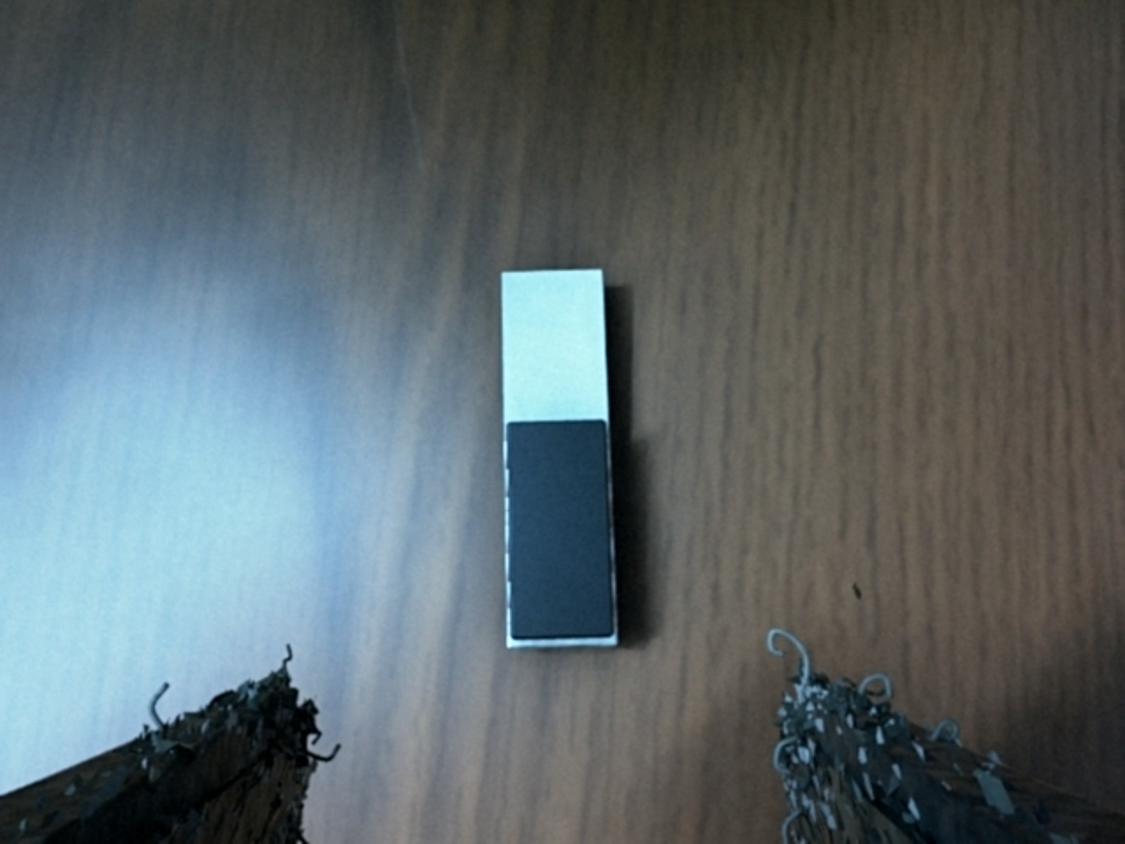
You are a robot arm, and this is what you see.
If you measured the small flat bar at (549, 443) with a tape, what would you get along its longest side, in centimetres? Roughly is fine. approximately 6 cm
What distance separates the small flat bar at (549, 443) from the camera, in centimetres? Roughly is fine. approximately 16 cm
